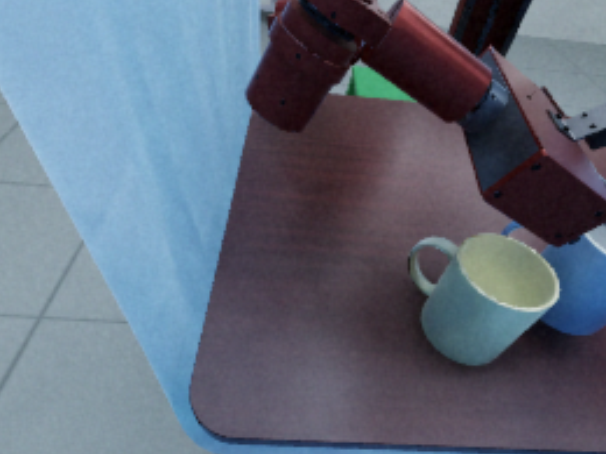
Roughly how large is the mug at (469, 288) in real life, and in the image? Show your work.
Real span ≈ 11.8 cm
Endpoints: (424, 330), (520, 242)
Span in the image = √((520 - 424)² + (330 - 242)²) = 130 px
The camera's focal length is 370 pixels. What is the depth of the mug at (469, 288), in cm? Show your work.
Distance = focal length · real span / span in the image = 370 · 11.8 / 130 = 33.6 cm
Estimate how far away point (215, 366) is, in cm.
32.3
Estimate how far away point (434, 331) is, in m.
0.34
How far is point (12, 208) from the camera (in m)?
1.41
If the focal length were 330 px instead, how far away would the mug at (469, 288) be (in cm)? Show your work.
Distance = focal length · real span / span in the image = 330 · 11.8 / 130 = 30.0 cm
